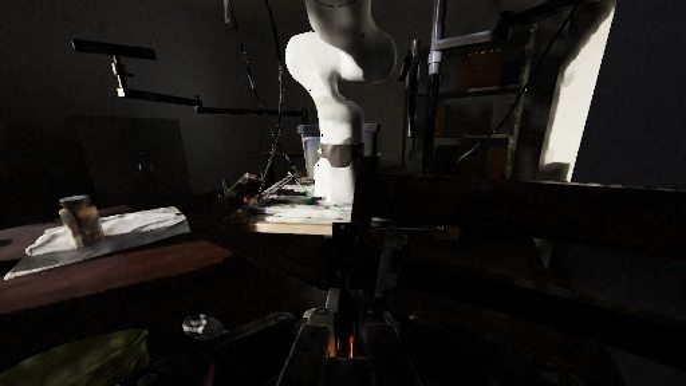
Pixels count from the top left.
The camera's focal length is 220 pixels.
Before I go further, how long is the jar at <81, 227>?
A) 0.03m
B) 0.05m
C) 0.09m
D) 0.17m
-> C)
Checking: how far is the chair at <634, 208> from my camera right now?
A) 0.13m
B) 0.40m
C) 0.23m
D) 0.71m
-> C)
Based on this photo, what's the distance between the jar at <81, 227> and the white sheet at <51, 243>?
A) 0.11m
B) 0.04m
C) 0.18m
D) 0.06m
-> A)
